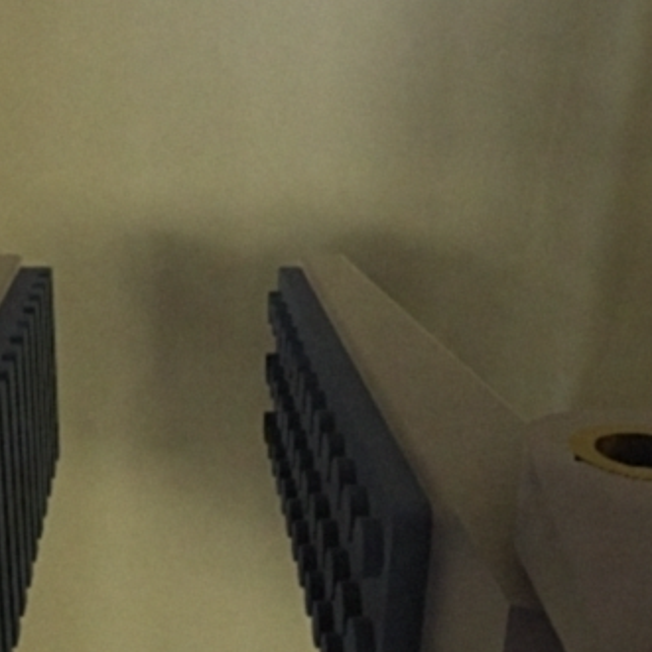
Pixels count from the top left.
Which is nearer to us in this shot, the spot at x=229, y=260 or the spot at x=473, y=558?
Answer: The spot at x=473, y=558.
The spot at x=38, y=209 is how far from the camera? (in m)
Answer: Roughly 0.144m.
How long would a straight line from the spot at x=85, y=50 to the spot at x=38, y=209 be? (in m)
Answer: Roughly 0.021m.
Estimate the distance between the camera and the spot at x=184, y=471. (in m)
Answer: Roughly 0.152m.
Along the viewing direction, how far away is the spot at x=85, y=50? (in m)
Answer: Roughly 0.138m.
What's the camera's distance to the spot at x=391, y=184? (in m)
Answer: Roughly 0.139m.
